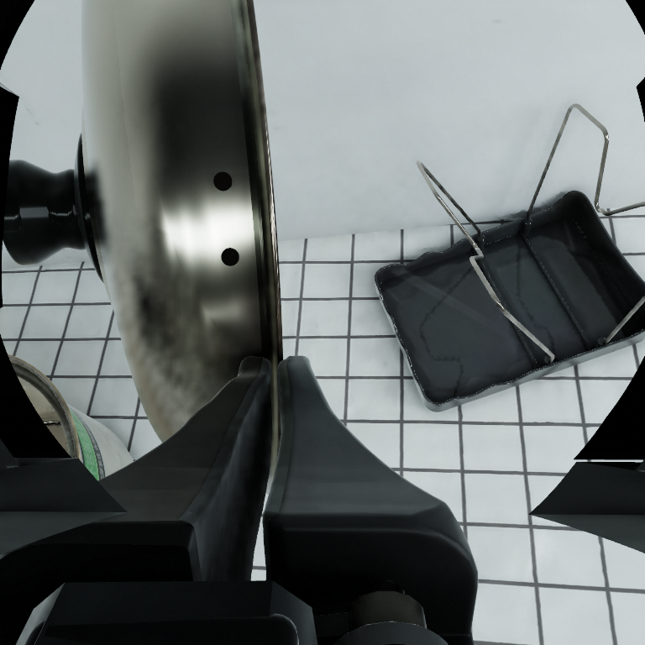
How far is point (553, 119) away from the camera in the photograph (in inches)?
17.21

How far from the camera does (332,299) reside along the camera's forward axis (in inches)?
21.22

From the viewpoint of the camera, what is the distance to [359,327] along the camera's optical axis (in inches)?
20.56

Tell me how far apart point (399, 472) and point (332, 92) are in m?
0.29

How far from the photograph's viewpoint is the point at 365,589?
0.06 meters

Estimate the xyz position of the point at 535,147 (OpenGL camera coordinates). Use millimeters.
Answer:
(172, 141, -463)

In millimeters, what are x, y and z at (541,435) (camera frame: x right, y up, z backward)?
(173, -89, -455)

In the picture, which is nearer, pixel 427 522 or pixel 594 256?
pixel 427 522

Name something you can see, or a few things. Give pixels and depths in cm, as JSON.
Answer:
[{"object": "black rack", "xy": [465, 301], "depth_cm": 51.3}]

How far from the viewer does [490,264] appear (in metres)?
0.53

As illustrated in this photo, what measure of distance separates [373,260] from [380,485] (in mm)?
485

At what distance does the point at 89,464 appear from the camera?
1.315 feet

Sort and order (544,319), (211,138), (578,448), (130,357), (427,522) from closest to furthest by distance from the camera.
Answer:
(427,522) → (211,138) → (130,357) → (578,448) → (544,319)

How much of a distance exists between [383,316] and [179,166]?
1.365 feet

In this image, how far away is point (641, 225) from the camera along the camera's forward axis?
52.2 cm

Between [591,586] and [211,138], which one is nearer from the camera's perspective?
[211,138]

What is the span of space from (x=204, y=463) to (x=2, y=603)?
2.9 centimetres

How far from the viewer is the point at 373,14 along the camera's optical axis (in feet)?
1.18
